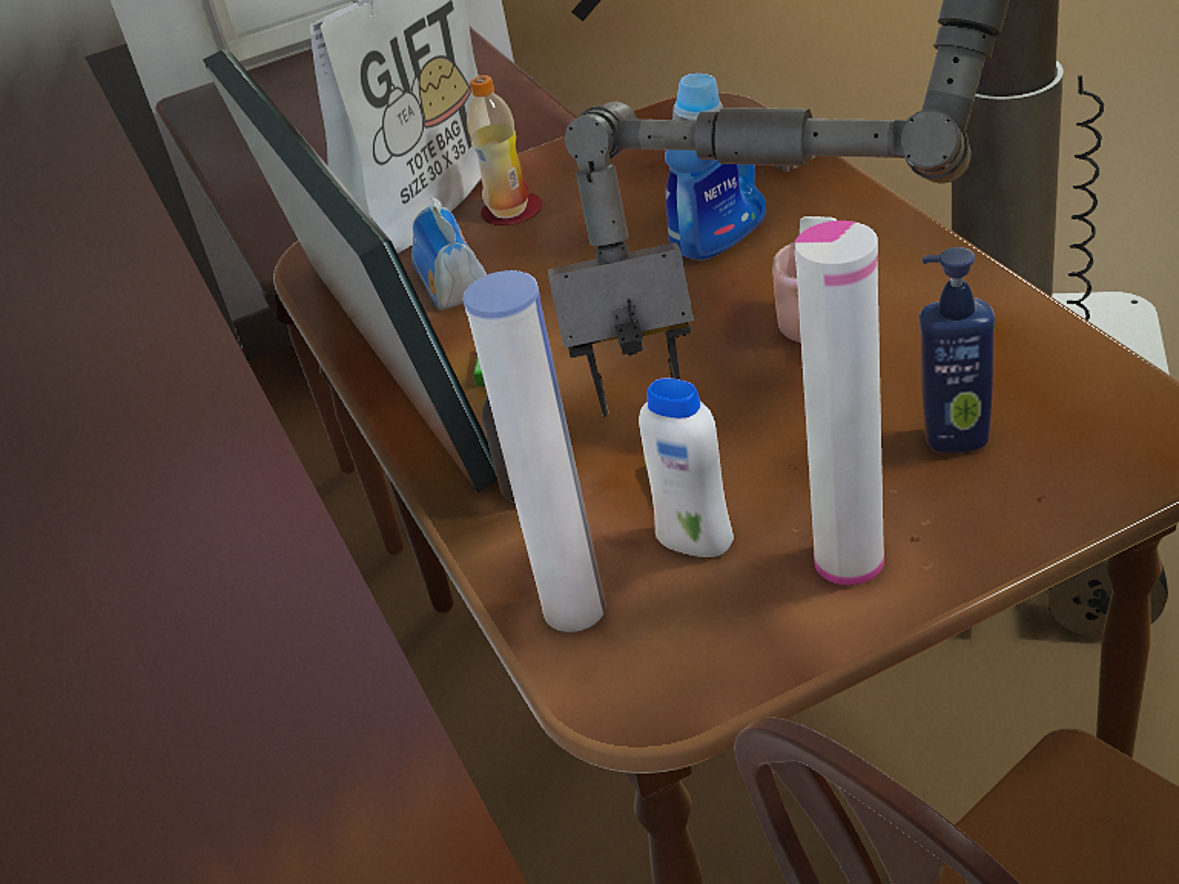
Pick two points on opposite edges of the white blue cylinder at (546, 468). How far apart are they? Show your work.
Physical size ≈ 6.4 cm
Endpoints: (509, 478), (574, 461)
Size in pixels = √((574 - 509)² + (478 - 461)²) = 67 px
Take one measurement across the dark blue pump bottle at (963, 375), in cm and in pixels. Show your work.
Physical size ≈ 7.5 cm
Endpoints: (921, 375), (993, 375)
Size in pixels = 993 - 921 = 72 px
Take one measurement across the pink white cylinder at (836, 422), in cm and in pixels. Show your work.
Physical size ≈ 7.0 cm
Endpoints: (806, 423), (881, 421)
Size in pixels = √((881 - 806)² + (423 - 421)²) = 75 px
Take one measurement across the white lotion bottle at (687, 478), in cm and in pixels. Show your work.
Physical size ≈ 7.5 cm
Endpoints: (651, 484), (721, 473)
Size in pixels = √((721 - 651)² + (484 - 473)²) = 71 px
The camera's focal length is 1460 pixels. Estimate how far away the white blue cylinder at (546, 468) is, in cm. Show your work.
Distance from the camera = focal length × physical size / size in pixels = 1460 × 6.4 / 67 = 139.5 cm
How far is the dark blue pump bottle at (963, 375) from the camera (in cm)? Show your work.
Distance from the camera = focal length × physical size / size in pixels = 1460 × 7.5 / 72 = 152.1 cm
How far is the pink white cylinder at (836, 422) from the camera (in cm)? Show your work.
Distance from the camera = focal length × physical size / size in pixels = 1460 × 7.0 / 75 = 136.3 cm
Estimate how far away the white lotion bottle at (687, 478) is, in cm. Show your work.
Distance from the camera = focal length × physical size / size in pixels = 1460 × 7.5 / 71 = 154.2 cm
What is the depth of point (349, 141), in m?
2.048
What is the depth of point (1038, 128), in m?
2.096
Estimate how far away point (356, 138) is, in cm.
201.6
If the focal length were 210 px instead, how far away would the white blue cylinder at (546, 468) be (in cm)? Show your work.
Distance from the camera = focal length × physical size / size in pixels = 210 × 6.4 / 67 = 20.1 cm
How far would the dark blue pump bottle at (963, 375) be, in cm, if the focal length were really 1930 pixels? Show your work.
Distance from the camera = focal length × physical size / size in pixels = 1930 × 7.5 / 72 = 201.0 cm
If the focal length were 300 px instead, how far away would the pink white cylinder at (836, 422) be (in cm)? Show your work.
Distance from the camera = focal length × physical size / size in pixels = 300 × 7.0 / 75 = 28.0 cm
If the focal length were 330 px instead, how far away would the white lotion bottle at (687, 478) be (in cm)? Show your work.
Distance from the camera = focal length × physical size / size in pixels = 330 × 7.5 / 71 = 34.9 cm
